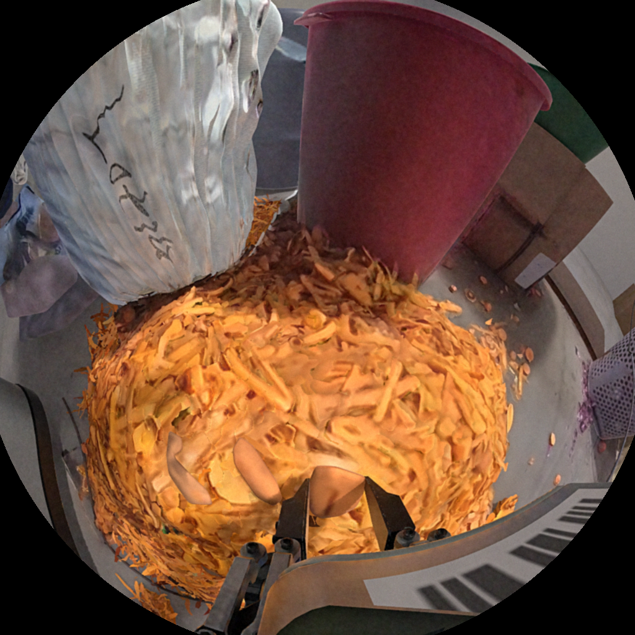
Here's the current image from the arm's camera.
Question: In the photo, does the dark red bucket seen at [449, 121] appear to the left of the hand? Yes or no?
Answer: no

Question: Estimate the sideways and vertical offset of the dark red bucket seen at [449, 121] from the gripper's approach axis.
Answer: right 14.3 cm and up 33.7 cm

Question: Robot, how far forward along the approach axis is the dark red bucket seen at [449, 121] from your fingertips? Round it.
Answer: 1 inch

